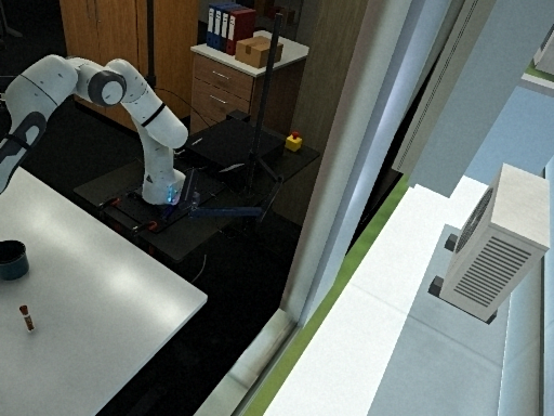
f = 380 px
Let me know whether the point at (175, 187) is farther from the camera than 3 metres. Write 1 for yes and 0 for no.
0
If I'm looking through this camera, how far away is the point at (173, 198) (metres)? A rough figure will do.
About 1.6 metres
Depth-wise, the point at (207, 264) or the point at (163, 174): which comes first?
The point at (163, 174)
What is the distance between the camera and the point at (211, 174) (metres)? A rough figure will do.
About 1.9 metres
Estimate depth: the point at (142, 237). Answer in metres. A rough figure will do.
About 1.5 metres
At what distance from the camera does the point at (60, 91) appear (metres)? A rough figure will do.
About 1.0 metres
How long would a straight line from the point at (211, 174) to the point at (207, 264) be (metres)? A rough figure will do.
About 0.9 metres
